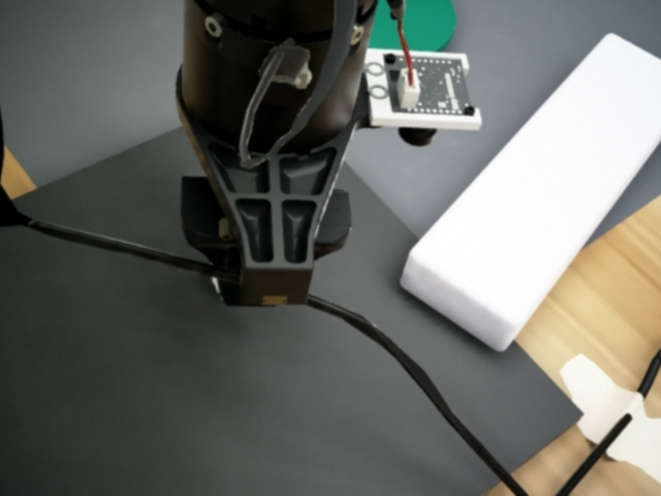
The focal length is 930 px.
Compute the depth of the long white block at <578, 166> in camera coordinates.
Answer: 0.434 m
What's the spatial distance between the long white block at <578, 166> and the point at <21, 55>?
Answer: 0.281 m
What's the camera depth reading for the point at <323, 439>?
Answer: 0.361 m
